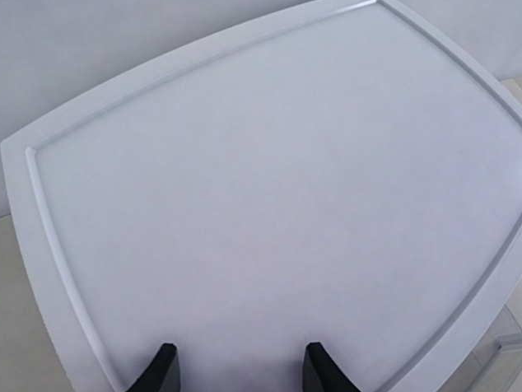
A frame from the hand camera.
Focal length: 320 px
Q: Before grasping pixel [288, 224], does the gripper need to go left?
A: no
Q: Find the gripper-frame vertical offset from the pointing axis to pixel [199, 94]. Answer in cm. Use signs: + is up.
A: 10.3
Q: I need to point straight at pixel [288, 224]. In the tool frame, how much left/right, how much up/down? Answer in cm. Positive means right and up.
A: (2.2, 4.3)
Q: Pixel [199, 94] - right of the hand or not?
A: no
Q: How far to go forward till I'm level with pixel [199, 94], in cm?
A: 9.8
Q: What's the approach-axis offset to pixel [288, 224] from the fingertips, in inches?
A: 1.7
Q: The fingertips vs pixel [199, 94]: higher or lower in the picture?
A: lower
